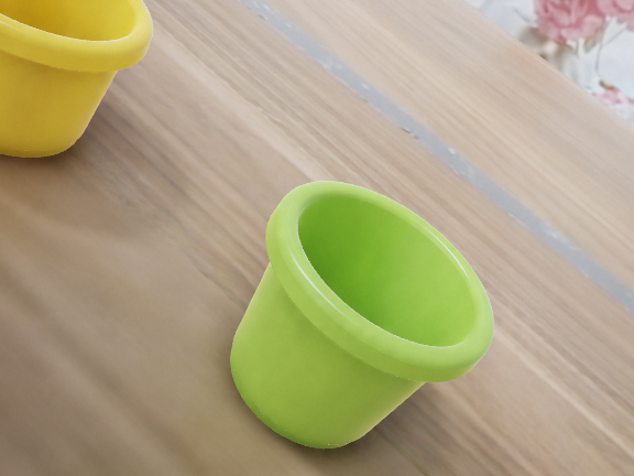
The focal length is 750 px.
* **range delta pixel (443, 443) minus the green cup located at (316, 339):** 3.9 centimetres.
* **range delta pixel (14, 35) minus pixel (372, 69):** -18.4 centimetres.
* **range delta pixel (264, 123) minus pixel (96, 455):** 11.7 centimetres.
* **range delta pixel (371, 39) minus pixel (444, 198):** 9.1 centimetres.
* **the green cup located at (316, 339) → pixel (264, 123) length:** 12.5 centimetres.
